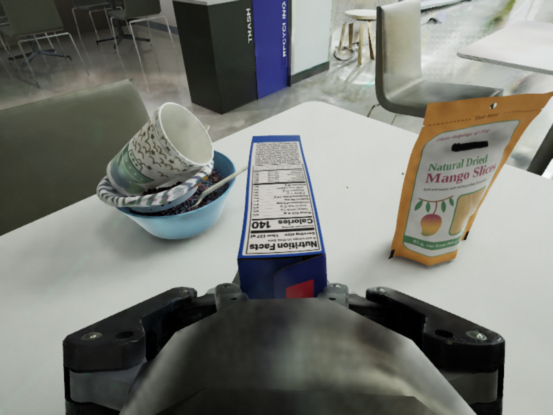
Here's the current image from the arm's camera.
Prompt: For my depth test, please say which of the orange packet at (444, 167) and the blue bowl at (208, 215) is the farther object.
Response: The blue bowl is further.

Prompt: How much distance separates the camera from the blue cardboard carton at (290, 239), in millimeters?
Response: 147 mm, roughly.

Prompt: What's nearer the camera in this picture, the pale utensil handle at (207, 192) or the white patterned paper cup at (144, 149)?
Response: That would be the white patterned paper cup.

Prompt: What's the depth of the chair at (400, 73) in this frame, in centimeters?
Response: Close to 172.1 cm.

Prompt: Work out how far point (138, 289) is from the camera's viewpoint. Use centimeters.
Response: Approximately 39.3 cm.

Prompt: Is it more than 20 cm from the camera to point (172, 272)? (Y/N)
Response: Y

